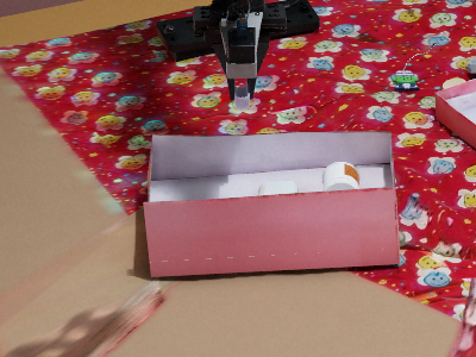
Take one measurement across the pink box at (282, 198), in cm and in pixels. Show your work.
Actual span ≈ 27.4 cm
Edges: (144, 206), (396, 193)
Span in pixels = sqrt((396 - 144)^2 + (206 - 193)^2) = 252 px
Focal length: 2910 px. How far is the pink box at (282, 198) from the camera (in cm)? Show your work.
Distance from the camera = focal length * actual span / span in pixels = 2910 * 27.4 / 252 = 316.4 cm
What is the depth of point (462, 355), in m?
3.062
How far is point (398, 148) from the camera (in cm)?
339.8
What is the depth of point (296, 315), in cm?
314.0
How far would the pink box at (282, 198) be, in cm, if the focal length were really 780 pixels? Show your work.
Distance from the camera = focal length * actual span / span in pixels = 780 * 27.4 / 252 = 84.8 cm
